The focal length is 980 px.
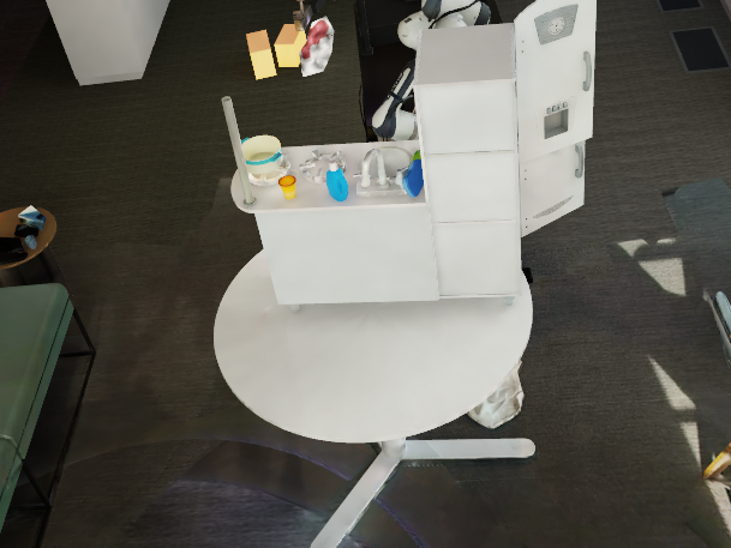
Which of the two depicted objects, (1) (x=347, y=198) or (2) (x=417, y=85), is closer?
(2) (x=417, y=85)

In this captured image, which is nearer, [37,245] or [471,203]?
[471,203]

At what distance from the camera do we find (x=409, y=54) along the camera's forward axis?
393.0cm

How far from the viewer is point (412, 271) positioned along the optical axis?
290.2 centimetres

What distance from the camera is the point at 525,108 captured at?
281.2cm

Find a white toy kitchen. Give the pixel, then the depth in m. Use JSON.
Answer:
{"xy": [486, 92], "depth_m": 2.471}

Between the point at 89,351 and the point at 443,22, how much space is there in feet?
7.10

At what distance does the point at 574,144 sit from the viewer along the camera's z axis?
3.02 m

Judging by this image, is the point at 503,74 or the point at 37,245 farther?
the point at 37,245

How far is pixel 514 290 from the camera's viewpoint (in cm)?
293.8

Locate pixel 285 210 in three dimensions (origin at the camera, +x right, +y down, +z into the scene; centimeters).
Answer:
(-22.9, -18.2, 278.0)

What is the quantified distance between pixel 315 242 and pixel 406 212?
0.969ft

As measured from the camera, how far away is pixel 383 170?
272.9cm

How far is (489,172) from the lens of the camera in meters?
2.64

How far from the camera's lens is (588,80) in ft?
9.21

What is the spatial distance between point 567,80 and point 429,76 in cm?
52.8

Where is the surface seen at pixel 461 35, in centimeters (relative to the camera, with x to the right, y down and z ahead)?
(25.8, -64.1, 261.8)

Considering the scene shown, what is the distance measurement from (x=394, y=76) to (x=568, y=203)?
3.343ft
